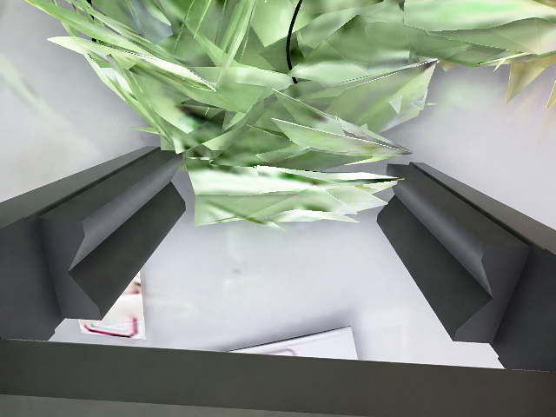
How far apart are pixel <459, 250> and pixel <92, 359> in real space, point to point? 64mm
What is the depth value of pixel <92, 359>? 26mm
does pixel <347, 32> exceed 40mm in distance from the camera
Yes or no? Yes
